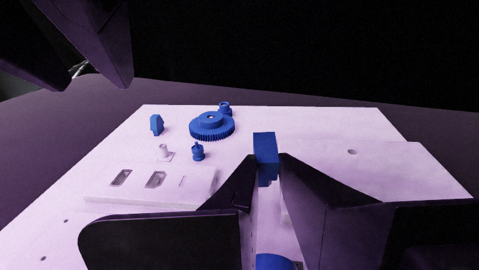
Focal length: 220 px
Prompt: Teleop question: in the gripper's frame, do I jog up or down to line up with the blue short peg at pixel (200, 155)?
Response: Go down.

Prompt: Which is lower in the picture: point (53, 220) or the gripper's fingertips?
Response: Point (53, 220) is lower in the picture.

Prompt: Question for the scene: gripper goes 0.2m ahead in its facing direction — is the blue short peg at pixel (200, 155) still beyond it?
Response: no

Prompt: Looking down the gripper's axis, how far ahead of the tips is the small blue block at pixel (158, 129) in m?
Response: Estimated 0.175m.

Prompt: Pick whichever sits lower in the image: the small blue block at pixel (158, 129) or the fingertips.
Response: In the image, the fingertips appear lower than the small blue block at pixel (158, 129).

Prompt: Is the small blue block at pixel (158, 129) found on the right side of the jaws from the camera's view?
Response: no

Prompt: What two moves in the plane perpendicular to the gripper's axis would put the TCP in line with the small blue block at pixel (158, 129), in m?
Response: It's 0.119m to the left and 0.048m down in the gripper's frame.

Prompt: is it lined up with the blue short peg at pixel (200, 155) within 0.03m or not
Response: no

